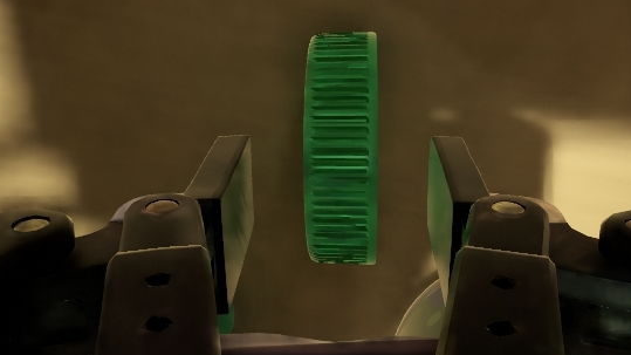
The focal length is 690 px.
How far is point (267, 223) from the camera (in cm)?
22.2
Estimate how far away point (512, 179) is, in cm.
21.6
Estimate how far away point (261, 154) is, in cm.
21.5
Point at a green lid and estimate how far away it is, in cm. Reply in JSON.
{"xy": [344, 109], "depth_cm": 15.4}
